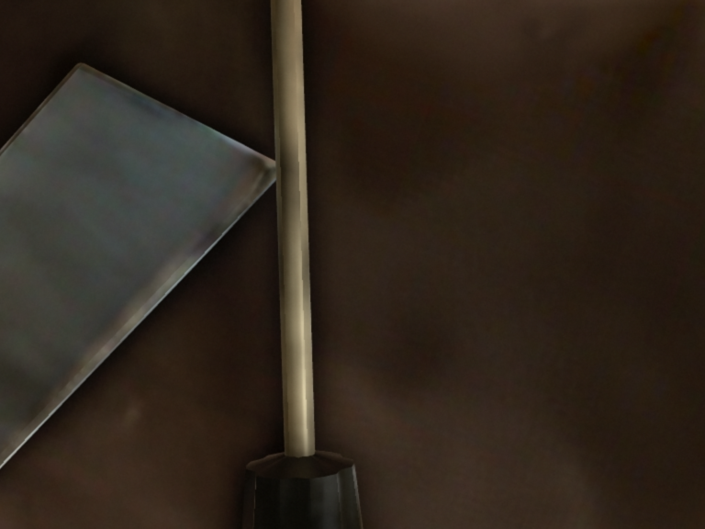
The distance between the lens and the pale grey rectangular slab at x=95, y=174 is 4.2 inches.
The pale grey rectangular slab at x=95, y=174 and point x=148, y=206 are 0.3 inches apart.
Point x=202, y=151 has a depth from the camera of 4.2 inches.
The scene depth at point x=26, y=258 is 4.2 inches.
The camera sees point x=210, y=227 at a depth of 4.2 inches.
The image puts point x=285, y=217 at a depth of 4.0 inches.
Point x=232, y=196 is at a depth of 4.2 inches.
